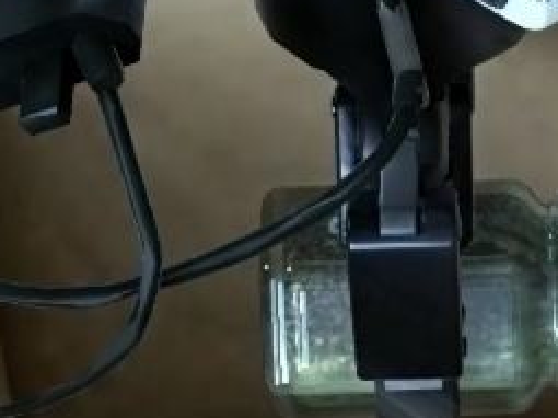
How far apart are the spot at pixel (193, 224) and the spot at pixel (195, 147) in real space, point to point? approx. 3 centimeters
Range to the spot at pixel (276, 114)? approx. 125 centimeters
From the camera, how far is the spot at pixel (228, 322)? approx. 132 centimeters
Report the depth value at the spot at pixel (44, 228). approx. 129 centimeters
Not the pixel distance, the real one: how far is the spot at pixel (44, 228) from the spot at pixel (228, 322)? approx. 7 centimeters
